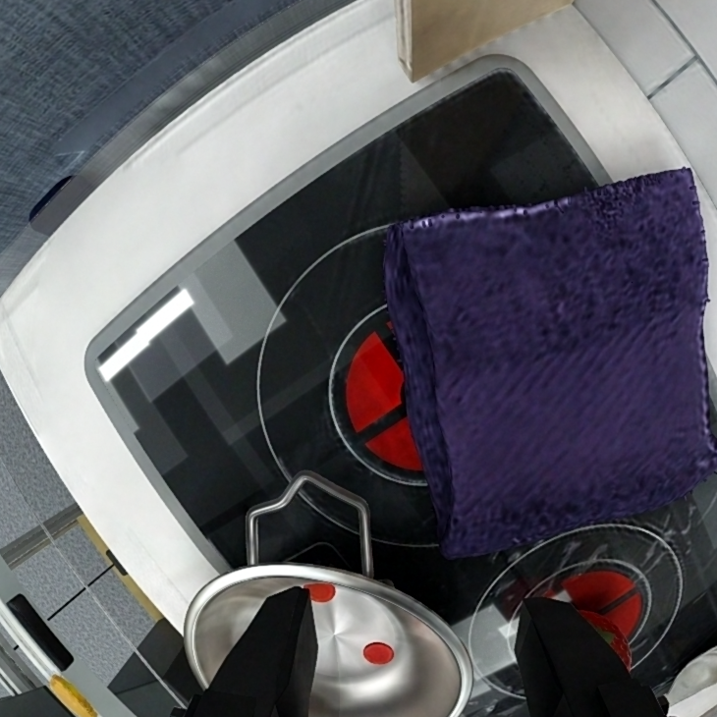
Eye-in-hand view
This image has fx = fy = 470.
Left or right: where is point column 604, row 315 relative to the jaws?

right

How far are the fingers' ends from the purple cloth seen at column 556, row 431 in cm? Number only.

6.8

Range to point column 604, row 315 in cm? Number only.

12.8

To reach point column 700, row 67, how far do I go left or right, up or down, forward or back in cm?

right by 8.7, up by 15.6, forward by 2.8

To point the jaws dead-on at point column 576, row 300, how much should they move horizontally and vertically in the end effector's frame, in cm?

right by 4.5, up by 8.1

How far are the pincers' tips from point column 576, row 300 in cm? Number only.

10.0

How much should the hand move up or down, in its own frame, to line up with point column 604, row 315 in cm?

up by 7.7

